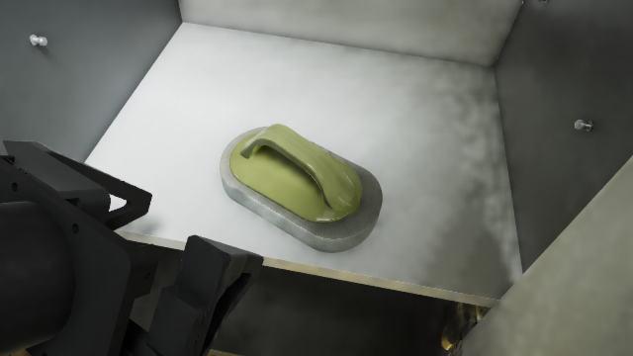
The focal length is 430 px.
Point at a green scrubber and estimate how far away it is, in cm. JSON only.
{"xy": [318, 211], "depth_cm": 31.8}
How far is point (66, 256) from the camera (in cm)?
16.0
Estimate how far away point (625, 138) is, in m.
0.230
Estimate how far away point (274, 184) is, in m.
0.331
